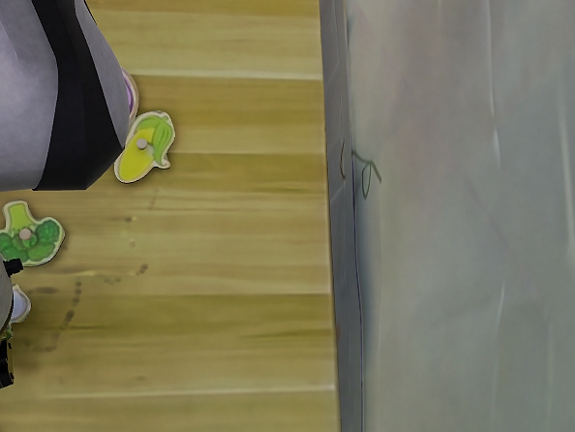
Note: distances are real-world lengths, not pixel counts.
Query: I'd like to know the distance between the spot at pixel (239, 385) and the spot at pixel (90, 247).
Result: 19.0 centimeters
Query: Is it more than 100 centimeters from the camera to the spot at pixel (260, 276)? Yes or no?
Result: No
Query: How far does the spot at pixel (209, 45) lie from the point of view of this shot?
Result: 81.9 centimeters
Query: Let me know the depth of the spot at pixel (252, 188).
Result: 78.8 centimeters
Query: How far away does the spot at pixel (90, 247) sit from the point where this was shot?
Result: 75.0 centimeters
